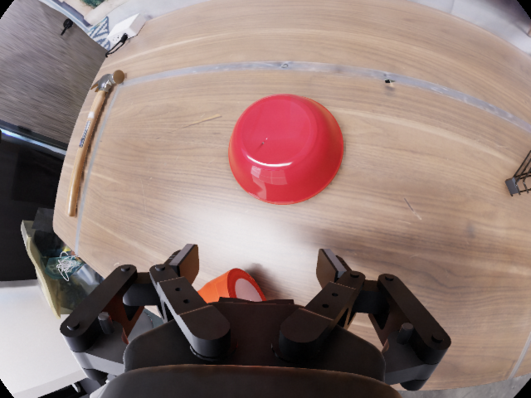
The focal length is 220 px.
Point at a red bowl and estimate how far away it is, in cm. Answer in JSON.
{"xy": [275, 129], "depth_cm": 24.7}
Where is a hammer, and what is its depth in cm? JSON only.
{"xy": [103, 92], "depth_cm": 43.1}
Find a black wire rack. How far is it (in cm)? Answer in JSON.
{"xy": [511, 188], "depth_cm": 18.3}
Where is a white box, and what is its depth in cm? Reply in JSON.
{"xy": [127, 25], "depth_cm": 43.6}
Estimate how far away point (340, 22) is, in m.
0.30
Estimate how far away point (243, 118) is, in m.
0.26
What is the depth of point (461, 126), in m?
0.23
